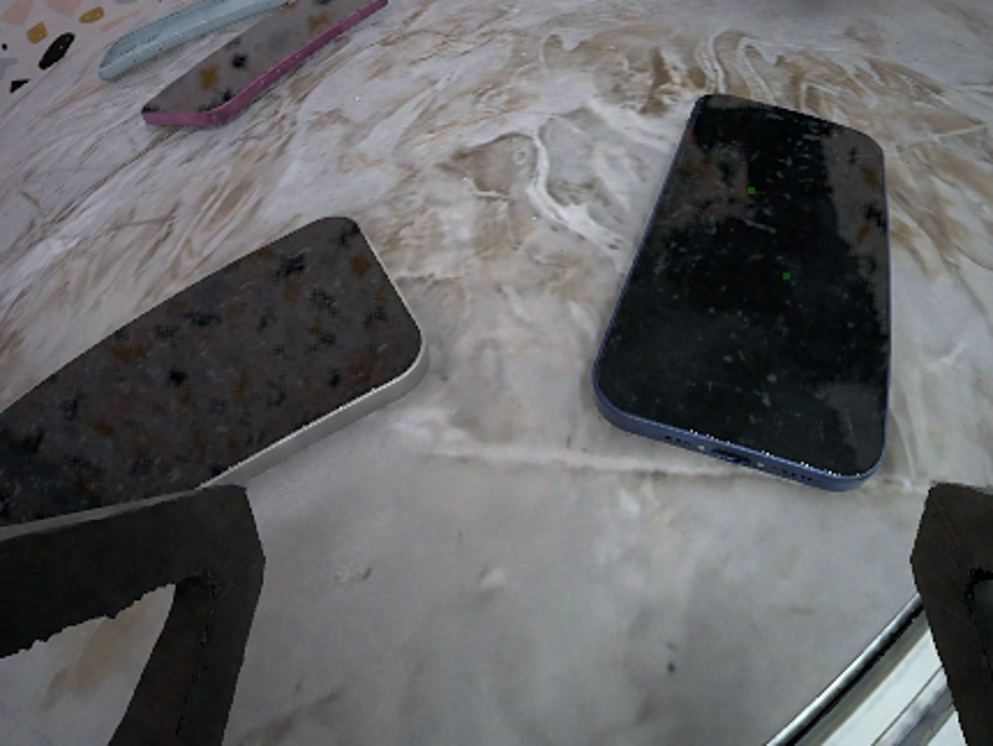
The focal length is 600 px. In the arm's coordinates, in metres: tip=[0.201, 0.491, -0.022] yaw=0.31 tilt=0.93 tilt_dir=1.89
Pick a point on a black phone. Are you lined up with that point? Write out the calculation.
Black phone: at (781, 294)
Going straight down, the gripper lands at: (592, 613)
Offset right in the picture ≈ 0.050 m
Offset up in the picture ≈ 0.077 m
Picture right, in the arm's axes = (cos(yaw), sin(yaw)) = (cos(0.31), sin(0.31)) = (0.952, 0.305)
Picture up, in the arm's axes = (-sin(yaw), cos(yaw)) = (-0.305, 0.952)
Move = offset right × picture right + offset up × picture up = 0.050 × (0.952, 0.305) + 0.077 × (-0.305, 0.952) = (0.024, 0.089) m
New position = tip + move = (0.201, 0.491) + (0.024, 0.089) = (0.225, 0.580) m
Length of the move = √(0.024² + 0.089²) = 0.092 m
Lined up (within 0.02 m)? 0.092 ≥ 0.02, so no
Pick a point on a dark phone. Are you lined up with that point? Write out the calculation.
Dark phone: at (225, 95)
Going straight down, the gripper lands at: (592, 613)
Offset right in the picture ≈ -0.163 m
Offset up in the picture ≈ 0.213 m
Picture right, in the arm's axes = (cos(yaw), sin(yaw)) = (cos(0.31), sin(0.31)) = (0.952, 0.305)
Picture up, in the arm's axes = (-sin(yaw), cos(yaw)) = (-0.305, 0.952)
Move = offset right × picture right + offset up × picture up = -0.163 × (0.952, 0.305) + 0.213 × (-0.305, 0.952) = (-0.220, 0.153) m
New position = tip + move = (0.201, 0.491) + (-0.220, 0.153) = (-0.019, 0.644) m
Length of the move = √((-0.220)² + 0.153²) = 0.268 m
Lined up (within 0.02 m)? 0.268 ≥ 0.02, so no
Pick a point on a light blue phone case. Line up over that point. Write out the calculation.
Light blue phone case: at (204, 24)
Going straight down, the gripper lands at: (592, 613)
Offset right in the picture ≈ -0.247 m
Offset up in the picture ≈ 0.345 m
Picture right, in the arm's axes = (cos(yaw), sin(yaw)) = (cos(0.31), sin(0.31)) = (0.952, 0.305)
Picture up, in the arm's axes = (-sin(yaw), cos(yaw)) = (-0.305, 0.952)
Move = offset right × picture right + offset up × picture up = -0.247 × (0.952, 0.305) + 0.345 × (-0.305, 0.952) = (-0.340, 0.253) m
New position = tip + move = (0.201, 0.491) + (-0.340, 0.253) = (-0.139, 0.744) m
Length of the move = √((-0.340)² + 0.253²) = 0.424 m
Lined up before the move (within 0.02 m)? 0.424 ≥ 0.02, so no
